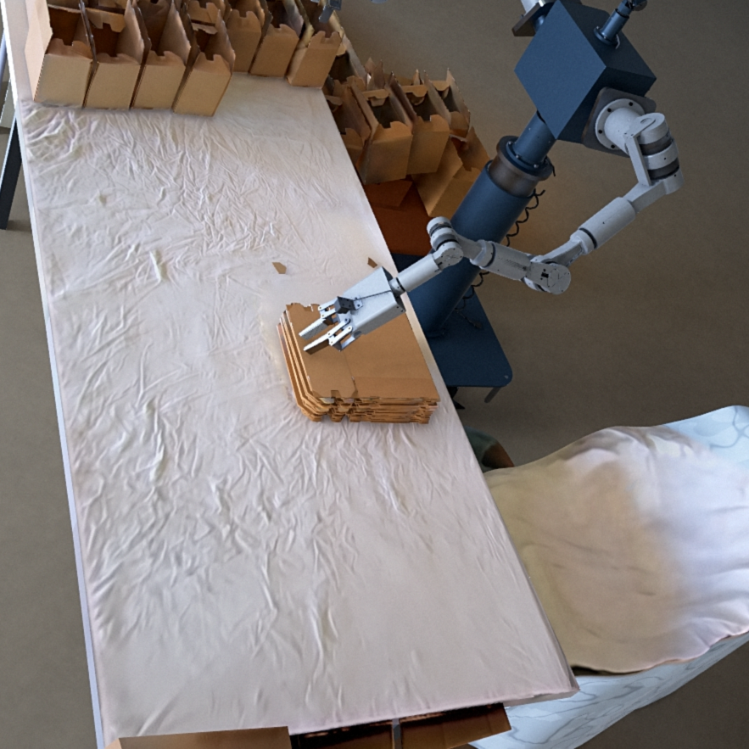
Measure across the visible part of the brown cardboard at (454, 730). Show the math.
Actual size ≈ 5.7 cm
Edge pixels: (452, 710), (457, 746)
Size in pixels = sqrt((457 - 452)^2 + (746 - 710)^2) = 36 px
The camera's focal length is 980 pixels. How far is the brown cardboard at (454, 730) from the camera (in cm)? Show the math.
Depth = focal length * actual size / size in pixels = 980 * 5.7 / 36 = 155.2 cm
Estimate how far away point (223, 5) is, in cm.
247.4
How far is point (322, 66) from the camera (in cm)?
268.4
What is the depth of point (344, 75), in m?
3.157
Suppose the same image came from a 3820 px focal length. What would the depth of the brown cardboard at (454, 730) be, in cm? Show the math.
Depth = focal length * actual size / size in pixels = 3820 * 5.7 / 36 = 604.8 cm
